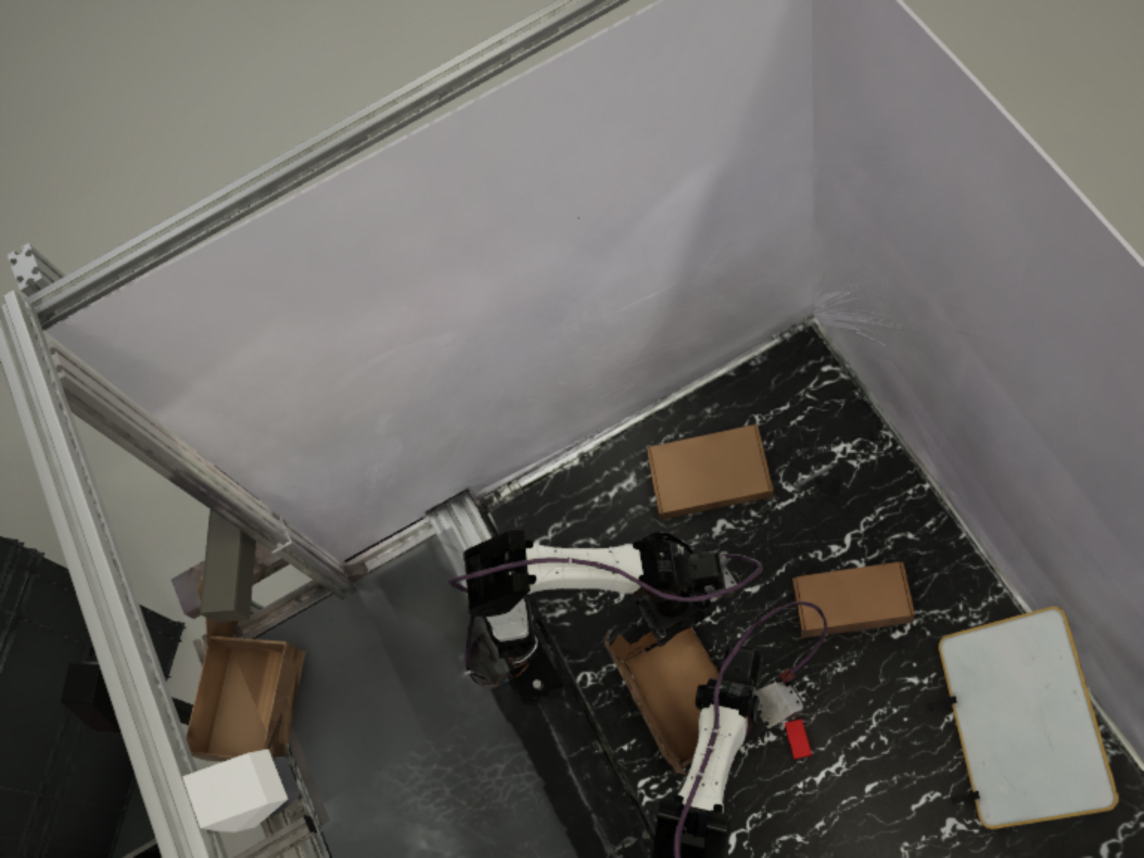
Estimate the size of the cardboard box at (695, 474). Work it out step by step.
True size ≈ 20.7 cm
Opposite edges: (652, 483), (766, 460)
Size in the image = √((766 − 652)² + (483 − 460)²) = 116 px
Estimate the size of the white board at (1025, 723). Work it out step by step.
True size ≈ 29.9 cm
Opposite edges: (997, 621), (1052, 819)
Size in the image = √((1052 − 997)² + (819 − 621)²) = 205 px
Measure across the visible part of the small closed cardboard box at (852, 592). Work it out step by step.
True size ≈ 10.0 cm
Opposite edges: (849, 569), (857, 629)
Size in the image = √((857 − 849)² + (629 − 569)²) = 61 px
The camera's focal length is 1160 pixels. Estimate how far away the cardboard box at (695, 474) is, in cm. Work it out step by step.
Distance from the camera = focal length × true size ÷ size in the image = 1160 × 20.7 ÷ 116 = 207.0 cm
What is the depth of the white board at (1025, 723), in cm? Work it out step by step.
Distance from the camera = focal length × true size ÷ size in the image = 1160 × 29.9 ÷ 205 = 169.2 cm
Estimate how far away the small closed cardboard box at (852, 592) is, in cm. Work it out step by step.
Distance from the camera = focal length × true size ÷ size in the image = 1160 × 10.0 ÷ 61 = 190.2 cm
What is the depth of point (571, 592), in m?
2.077
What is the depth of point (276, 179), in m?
1.343
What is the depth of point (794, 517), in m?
2.052
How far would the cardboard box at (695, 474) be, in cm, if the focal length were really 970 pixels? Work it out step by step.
Distance from the camera = focal length × true size ÷ size in the image = 970 × 20.7 ÷ 116 = 173.1 cm
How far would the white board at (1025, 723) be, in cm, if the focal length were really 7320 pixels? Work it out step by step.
Distance from the camera = focal length × true size ÷ size in the image = 7320 × 29.9 ÷ 205 = 1067.6 cm
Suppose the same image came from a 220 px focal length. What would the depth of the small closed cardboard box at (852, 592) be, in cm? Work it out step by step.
Distance from the camera = focal length × true size ÷ size in the image = 220 × 10.0 ÷ 61 = 36.1 cm
